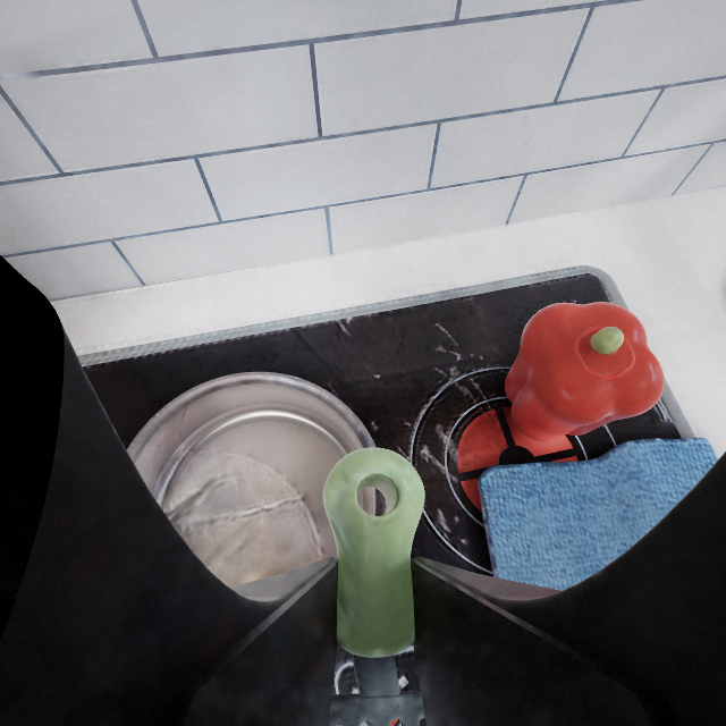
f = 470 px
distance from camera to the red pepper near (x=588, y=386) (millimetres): 156
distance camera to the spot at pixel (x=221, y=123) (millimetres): 173
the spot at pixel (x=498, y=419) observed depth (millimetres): 210
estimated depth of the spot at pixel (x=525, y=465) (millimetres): 193
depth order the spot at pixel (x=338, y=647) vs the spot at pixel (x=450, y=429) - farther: spot at pixel (x=450, y=429)
